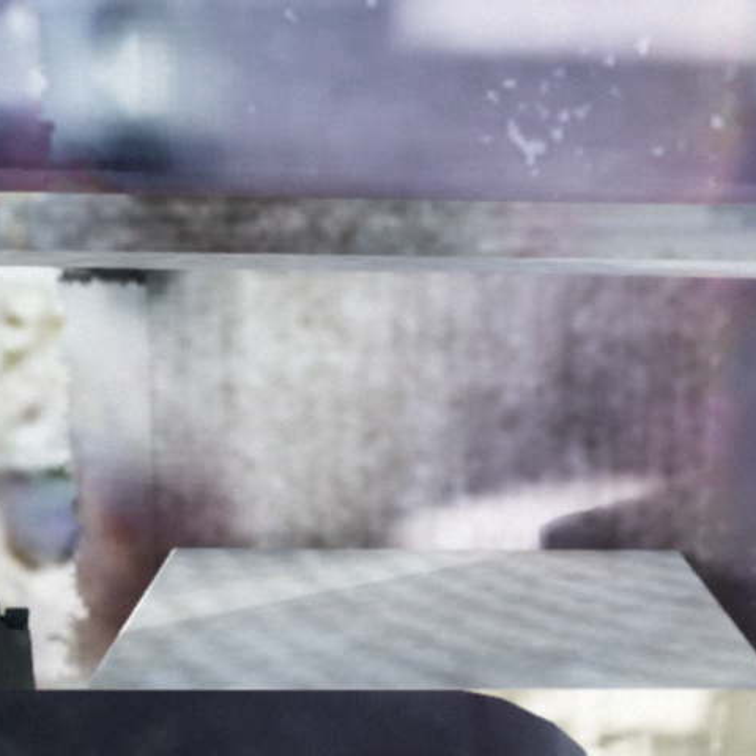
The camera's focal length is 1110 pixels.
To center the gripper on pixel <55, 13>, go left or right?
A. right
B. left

B.

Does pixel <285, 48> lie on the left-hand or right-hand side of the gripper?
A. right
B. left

B.

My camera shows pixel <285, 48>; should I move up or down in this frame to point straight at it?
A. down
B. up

B.

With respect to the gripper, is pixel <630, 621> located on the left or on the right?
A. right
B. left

A.

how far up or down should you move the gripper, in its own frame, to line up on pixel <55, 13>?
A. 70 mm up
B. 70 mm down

A.

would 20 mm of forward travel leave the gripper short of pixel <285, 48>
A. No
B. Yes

B.

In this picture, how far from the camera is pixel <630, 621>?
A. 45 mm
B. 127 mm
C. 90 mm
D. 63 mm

B.

